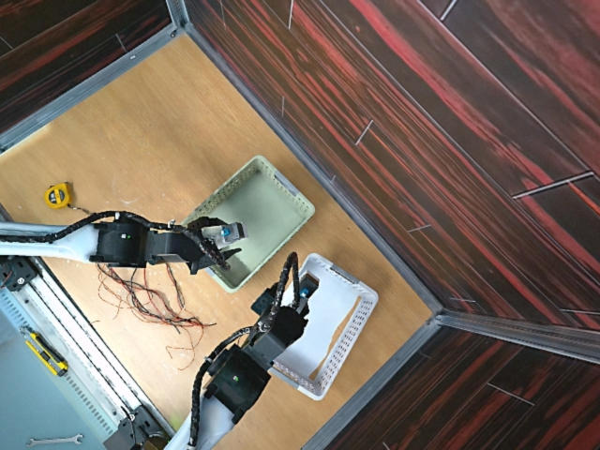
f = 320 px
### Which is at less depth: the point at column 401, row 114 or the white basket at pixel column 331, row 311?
The point at column 401, row 114.

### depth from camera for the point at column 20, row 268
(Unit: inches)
31 inches.

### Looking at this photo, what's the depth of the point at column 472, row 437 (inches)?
22 inches.

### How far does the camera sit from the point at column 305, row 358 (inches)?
34 inches.

